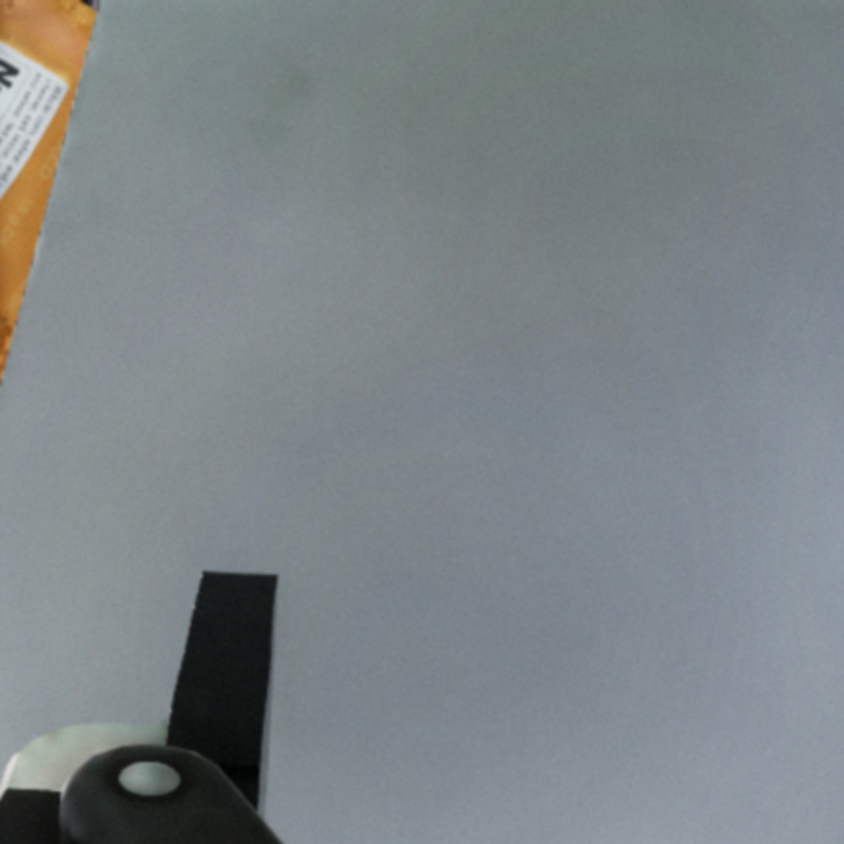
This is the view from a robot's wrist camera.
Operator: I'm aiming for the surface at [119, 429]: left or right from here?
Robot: Left.
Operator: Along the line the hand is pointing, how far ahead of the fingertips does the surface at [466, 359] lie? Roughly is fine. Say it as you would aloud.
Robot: Six centimetres.
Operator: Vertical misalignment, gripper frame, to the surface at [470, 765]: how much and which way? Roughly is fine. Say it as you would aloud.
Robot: Down by four centimetres.
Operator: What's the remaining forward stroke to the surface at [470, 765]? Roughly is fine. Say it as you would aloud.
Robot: Six centimetres.
